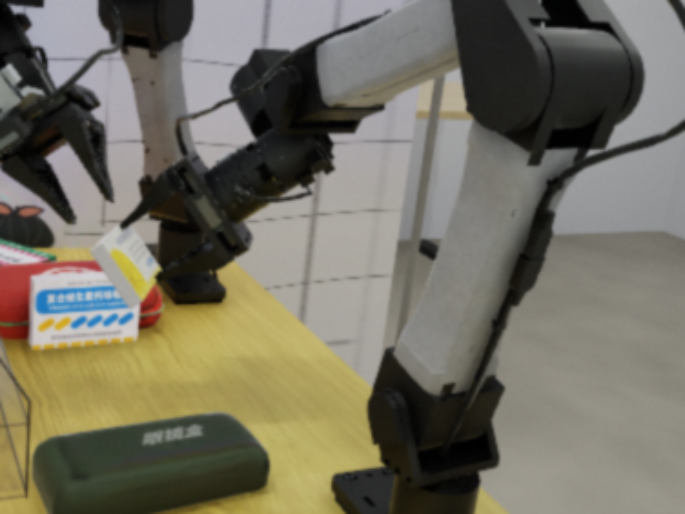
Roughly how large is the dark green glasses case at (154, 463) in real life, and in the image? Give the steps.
Physical span: about 18.7 cm
Edges: (37, 490), (258, 440)
Apparent span = sqrt((258 - 37)^2 + (490 - 440)^2) = 227 px
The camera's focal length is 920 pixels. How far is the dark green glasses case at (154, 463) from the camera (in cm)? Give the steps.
Distance = focal length * physical span / apparent span = 920 * 18.7 / 227 = 75.8 cm
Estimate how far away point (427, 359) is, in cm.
64.8
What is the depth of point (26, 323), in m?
1.008
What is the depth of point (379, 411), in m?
0.672
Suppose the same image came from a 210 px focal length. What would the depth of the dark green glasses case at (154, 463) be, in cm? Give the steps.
Distance = focal length * physical span / apparent span = 210 * 18.7 / 227 = 17.3 cm
